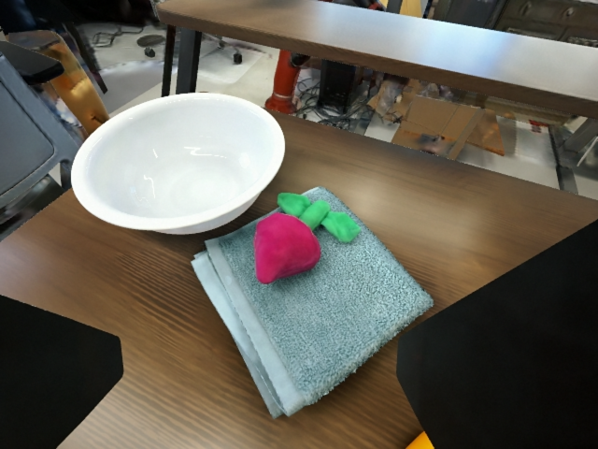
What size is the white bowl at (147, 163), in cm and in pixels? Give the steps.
Actual size ≈ 20.2 cm
Edge pixels: (72, 163), (281, 163)
Apparent size = 281 - 72 = 209 px
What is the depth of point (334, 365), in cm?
20.2
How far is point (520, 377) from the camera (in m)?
0.034
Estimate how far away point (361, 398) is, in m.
0.215
